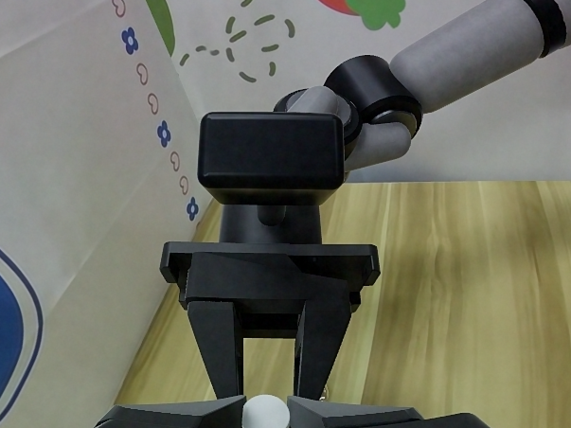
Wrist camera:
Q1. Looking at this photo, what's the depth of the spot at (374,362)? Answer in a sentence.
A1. The distance between the lens and the spot at (374,362) is 36.2 cm.

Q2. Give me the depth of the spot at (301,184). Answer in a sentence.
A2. From the lens, the spot at (301,184) is about 10.1 cm away.

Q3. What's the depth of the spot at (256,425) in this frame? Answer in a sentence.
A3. Measured from the camera, the spot at (256,425) is 10.4 cm away.

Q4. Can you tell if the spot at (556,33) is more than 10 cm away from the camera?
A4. Yes

